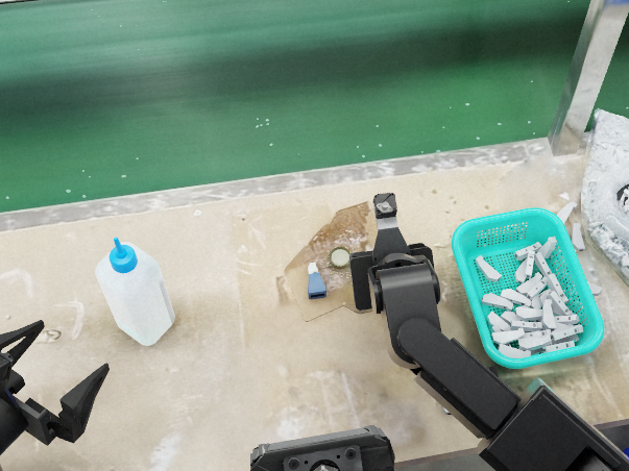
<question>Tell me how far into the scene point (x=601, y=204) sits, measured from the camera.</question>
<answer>Somewhere near 1.30 meters.</answer>
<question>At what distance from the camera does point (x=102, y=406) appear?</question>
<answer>Roughly 1.20 meters from the viewpoint.</answer>
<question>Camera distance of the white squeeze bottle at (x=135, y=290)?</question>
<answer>Looks like 1.12 meters.</answer>
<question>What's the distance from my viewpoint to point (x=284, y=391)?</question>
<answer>The camera is 1.21 meters from point (x=284, y=391).</answer>
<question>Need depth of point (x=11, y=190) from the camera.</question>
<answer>It's roughly 1.38 meters from the lens.</answer>
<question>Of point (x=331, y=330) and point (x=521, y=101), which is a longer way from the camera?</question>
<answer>Point (x=521, y=101) is the more distant one.</answer>
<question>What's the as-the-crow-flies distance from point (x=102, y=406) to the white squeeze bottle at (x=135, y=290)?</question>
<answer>That's roughly 0.18 meters.</answer>
